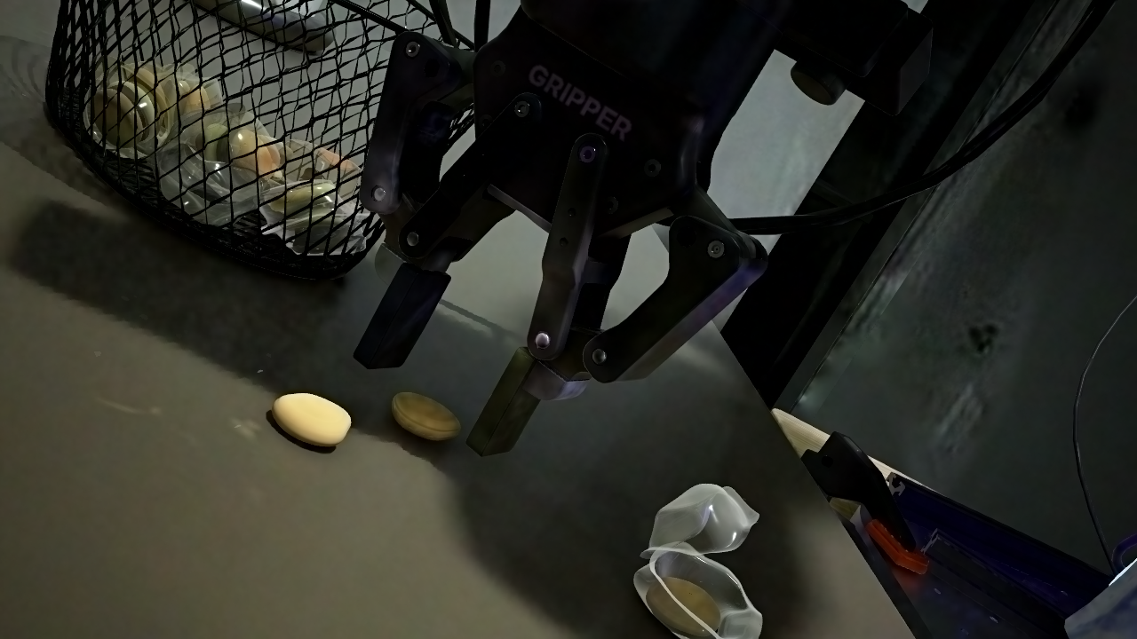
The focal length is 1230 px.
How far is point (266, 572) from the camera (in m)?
0.28
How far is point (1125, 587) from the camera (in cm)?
61.1
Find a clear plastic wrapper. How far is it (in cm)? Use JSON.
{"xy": [683, 540], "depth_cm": 36.1}
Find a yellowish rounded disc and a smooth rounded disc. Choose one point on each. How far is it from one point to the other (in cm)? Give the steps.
Yellowish rounded disc: at (428, 425), depth ≈ 39.7 cm
Smooth rounded disc: at (325, 414), depth ≈ 35.8 cm
Difference across the image ≈ 2.6 cm
Depth difference = 39.7 − 35.8 = 3.9 cm
Straight-line distance = √(difference across the image² + depth difference²) = √(2.6² + 3.9²) = 4.7 cm
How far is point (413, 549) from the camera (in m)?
0.33
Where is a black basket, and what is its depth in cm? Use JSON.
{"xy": [66, 115], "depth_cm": 49.5}
